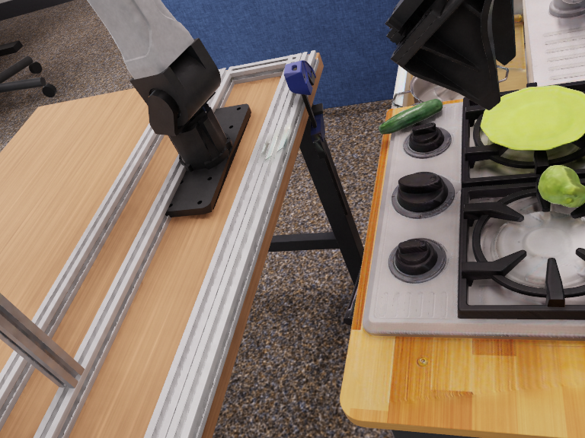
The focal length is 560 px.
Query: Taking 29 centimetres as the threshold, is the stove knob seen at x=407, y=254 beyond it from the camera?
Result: yes
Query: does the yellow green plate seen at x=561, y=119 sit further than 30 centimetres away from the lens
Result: yes
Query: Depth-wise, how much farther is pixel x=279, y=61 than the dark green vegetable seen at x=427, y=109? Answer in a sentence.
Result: The gap is 20.6 centimetres.
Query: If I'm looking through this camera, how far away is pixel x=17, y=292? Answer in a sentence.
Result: It's roughly 65.3 centimetres from the lens.
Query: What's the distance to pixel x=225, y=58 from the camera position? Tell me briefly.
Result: Roughly 155.9 centimetres.
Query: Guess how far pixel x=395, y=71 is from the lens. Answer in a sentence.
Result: I'd say 148.0 centimetres.
